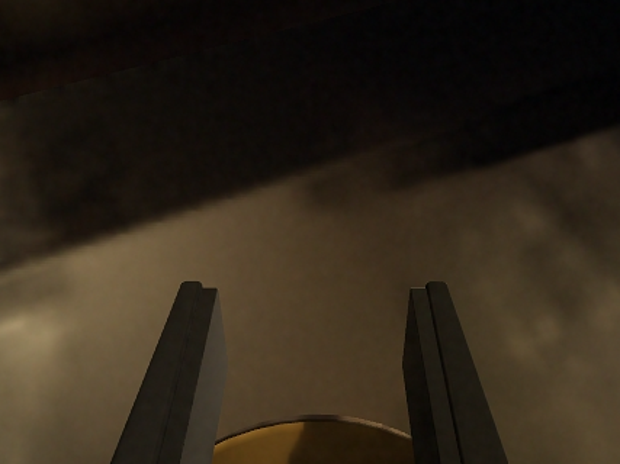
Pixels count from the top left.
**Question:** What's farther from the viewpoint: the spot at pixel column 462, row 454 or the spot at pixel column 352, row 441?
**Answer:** The spot at pixel column 352, row 441.

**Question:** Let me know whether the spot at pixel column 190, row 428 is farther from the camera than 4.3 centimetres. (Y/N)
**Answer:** Y.

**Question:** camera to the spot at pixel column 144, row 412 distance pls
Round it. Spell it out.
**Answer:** Nine centimetres.

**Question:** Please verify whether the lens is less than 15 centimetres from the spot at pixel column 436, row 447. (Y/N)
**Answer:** Y.

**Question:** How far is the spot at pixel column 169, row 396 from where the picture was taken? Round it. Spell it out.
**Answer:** Ten centimetres.

